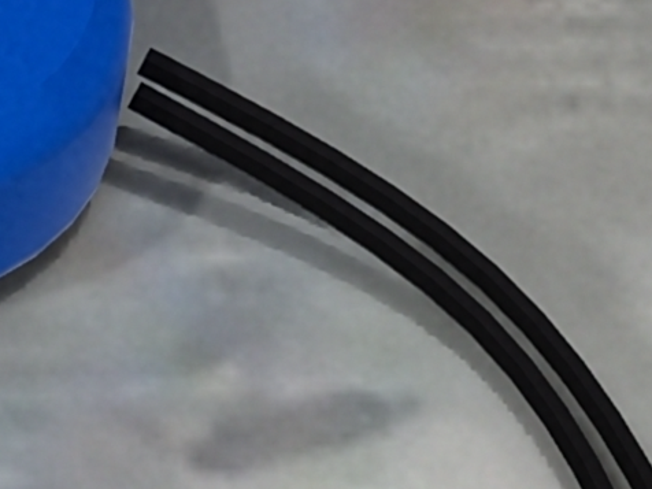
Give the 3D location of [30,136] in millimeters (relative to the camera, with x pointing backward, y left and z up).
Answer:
(-623, 34, 12)

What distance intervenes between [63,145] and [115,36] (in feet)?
0.050

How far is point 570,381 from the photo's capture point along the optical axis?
0.644m

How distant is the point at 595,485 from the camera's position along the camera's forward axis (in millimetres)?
634

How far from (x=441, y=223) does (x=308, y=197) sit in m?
0.017

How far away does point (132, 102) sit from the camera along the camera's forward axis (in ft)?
2.121

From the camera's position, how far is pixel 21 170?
24.57 inches

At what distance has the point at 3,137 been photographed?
24.45 inches

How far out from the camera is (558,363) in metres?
0.645

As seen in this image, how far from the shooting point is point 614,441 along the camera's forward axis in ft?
2.097

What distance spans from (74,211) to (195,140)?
0.056 feet

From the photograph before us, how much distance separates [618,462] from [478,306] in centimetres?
2.6

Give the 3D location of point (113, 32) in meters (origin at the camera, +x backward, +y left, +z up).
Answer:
(-0.633, 0.025, 0.025)

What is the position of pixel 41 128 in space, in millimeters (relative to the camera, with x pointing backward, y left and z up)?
(-624, 33, 13)

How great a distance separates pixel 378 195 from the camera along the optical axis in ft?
2.136

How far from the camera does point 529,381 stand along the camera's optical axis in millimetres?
642
